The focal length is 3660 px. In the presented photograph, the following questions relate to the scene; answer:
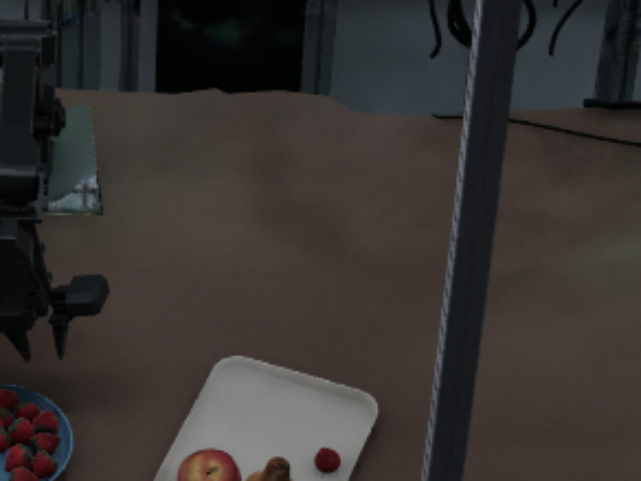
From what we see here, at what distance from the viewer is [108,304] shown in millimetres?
4735

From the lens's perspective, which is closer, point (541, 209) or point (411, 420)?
point (411, 420)

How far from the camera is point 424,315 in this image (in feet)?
15.593

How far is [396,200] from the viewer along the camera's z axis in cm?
490.8

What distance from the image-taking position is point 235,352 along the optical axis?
15.369ft

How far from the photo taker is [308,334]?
471.5cm

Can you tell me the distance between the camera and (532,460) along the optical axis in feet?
15.015

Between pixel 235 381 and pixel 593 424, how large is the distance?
0.457m

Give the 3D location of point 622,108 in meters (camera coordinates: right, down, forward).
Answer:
(0.419, -0.183, 5.061)

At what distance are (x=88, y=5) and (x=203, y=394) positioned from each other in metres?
1.205

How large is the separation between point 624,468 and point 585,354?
0.202m

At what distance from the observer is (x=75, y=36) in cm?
569.7

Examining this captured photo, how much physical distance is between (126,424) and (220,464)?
0.184 metres

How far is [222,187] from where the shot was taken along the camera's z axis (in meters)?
4.908

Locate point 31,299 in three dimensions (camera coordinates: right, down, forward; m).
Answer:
(-0.343, 0.070, 4.357)
